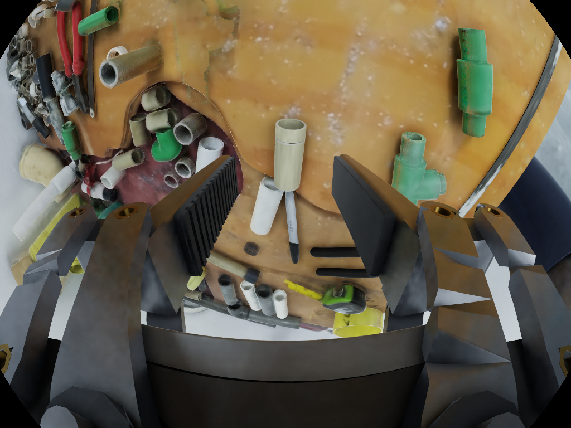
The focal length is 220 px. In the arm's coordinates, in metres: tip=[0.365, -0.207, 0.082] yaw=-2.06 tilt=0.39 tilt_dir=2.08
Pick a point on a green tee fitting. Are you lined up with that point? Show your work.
Green tee fitting: pixel (420, 181)
Spot straight below the gripper: (307, 115)
Error right in the picture ≈ 0.100 m
Error up in the picture ≈ -0.030 m
Picture right, in the arm's axes = (cos(yaw), sin(yaw)) = (cos(-2.06), sin(-2.06)) = (-0.470, -0.883)
Picture up, in the arm's axes = (-sin(yaw), cos(yaw)) = (0.883, -0.470)
Move = error right * picture right + error up * picture up = 0.100 * (-0.470, -0.883) + (-0.030) * (0.883, -0.470) = (-0.073, -0.074) m
Goal = tip + move = (0.365, -0.207) + (-0.073, -0.074) = (0.292, -0.281) m
Distance to move = sqrt((-0.073)^2 + (-0.074)^2) = 0.104 m
Lined up (within 0.02 m)? 0.104 >= 0.02, so no
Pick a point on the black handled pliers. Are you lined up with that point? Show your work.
Black handled pliers: pixel (324, 253)
Spot straight below the gripper: (307, 115)
Error right in the picture ≈ 0.035 m
Error up in the picture ≈ -0.178 m
Picture right, in the arm's axes = (cos(yaw), sin(yaw)) = (cos(-2.06), sin(-2.06)) = (-0.470, -0.883)
Picture up, in the arm's axes = (-sin(yaw), cos(yaw)) = (0.883, -0.470)
Move = error right * picture right + error up * picture up = 0.035 * (-0.470, -0.883) + (-0.178) * (0.883, -0.470) = (-0.174, 0.053) m
Goal = tip + move = (0.365, -0.207) + (-0.174, 0.053) = (0.191, -0.154) m
Distance to move = sqrt((-0.174)^2 + 0.053^2) = 0.182 m
Lined up (within 0.02 m)? 0.182 >= 0.02, so no
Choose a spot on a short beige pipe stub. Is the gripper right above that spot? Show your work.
Short beige pipe stub: pixel (136, 127)
Spot straight below the gripper: (307, 115)
Error right in the picture ≈ -0.189 m
Error up in the picture ≈ -0.010 m
Picture right, in the arm's axes = (cos(yaw), sin(yaw)) = (cos(-2.06), sin(-2.06)) = (-0.470, -0.883)
Picture up, in the arm's axes = (-sin(yaw), cos(yaw)) = (0.883, -0.470)
Move = error right * picture right + error up * picture up = -0.189 * (-0.470, -0.883) + (-0.010) * (0.883, -0.470) = (0.080, 0.172) m
Goal = tip + move = (0.365, -0.207) + (0.080, 0.172) = (0.445, -0.035) m
Distance to move = sqrt(0.080^2 + 0.172^2) = 0.190 m
Lined up (within 0.02 m)? 0.190 >= 0.02, so no
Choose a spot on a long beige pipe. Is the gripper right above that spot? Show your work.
Long beige pipe: pixel (232, 267)
Spot straight below the gripper: (307, 115)
Error right in the picture ≈ -0.110 m
Error up in the picture ≈ -0.261 m
Picture right, in the arm's axes = (cos(yaw), sin(yaw)) = (cos(-2.06), sin(-2.06)) = (-0.470, -0.883)
Picture up, in the arm's axes = (-sin(yaw), cos(yaw)) = (0.883, -0.470)
Move = error right * picture right + error up * picture up = -0.110 * (-0.470, -0.883) + (-0.261) * (0.883, -0.470) = (-0.179, 0.220) m
Goal = tip + move = (0.365, -0.207) + (-0.179, 0.220) = (0.186, 0.013) m
Distance to move = sqrt((-0.179)^2 + 0.220^2) = 0.284 m
Lined up (within 0.02 m)? 0.284 >= 0.02, so no
